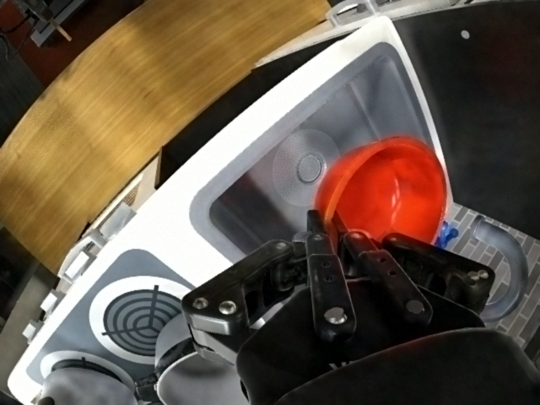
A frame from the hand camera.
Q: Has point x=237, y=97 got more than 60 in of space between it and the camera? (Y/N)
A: N.
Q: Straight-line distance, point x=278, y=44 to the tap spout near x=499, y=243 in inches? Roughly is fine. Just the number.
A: 28
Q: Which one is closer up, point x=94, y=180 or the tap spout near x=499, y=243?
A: tap spout near x=499, y=243
